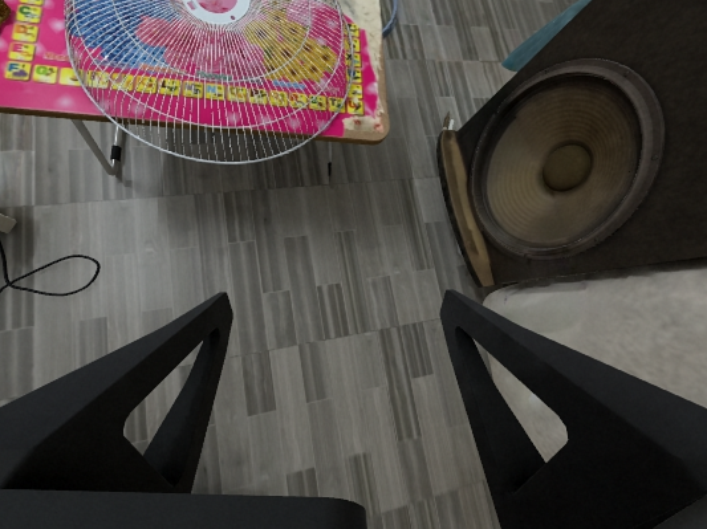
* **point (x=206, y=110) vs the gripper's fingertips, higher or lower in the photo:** Higher.
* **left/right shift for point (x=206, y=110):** 19.0 centimeters left.
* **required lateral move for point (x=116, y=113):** Left.
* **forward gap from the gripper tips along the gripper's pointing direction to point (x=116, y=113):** 33.1 centimeters.
